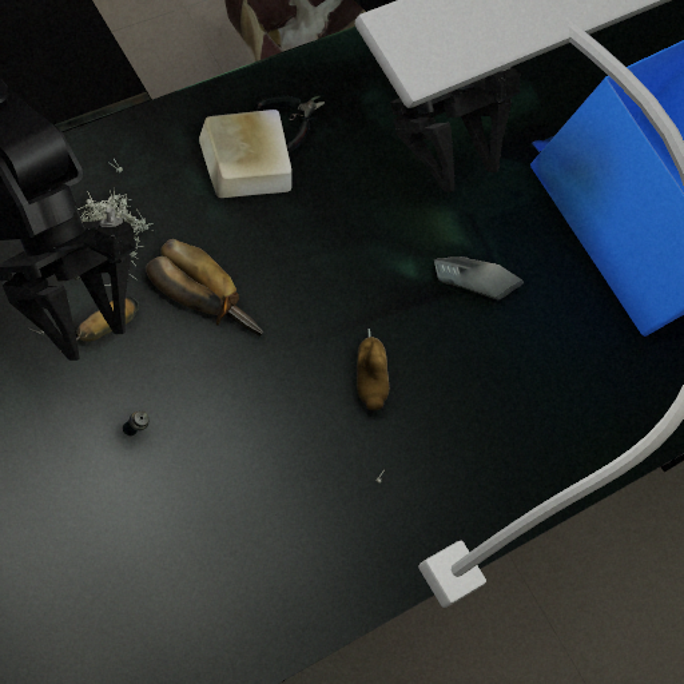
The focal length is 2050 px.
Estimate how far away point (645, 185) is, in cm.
212.4
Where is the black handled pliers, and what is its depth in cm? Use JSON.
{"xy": [282, 103], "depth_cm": 215.0}
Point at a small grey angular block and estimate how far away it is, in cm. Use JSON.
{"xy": [498, 287], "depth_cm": 216.0}
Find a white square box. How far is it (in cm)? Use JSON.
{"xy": [230, 160], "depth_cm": 206.3}
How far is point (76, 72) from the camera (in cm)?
262.8
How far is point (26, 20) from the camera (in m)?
2.629
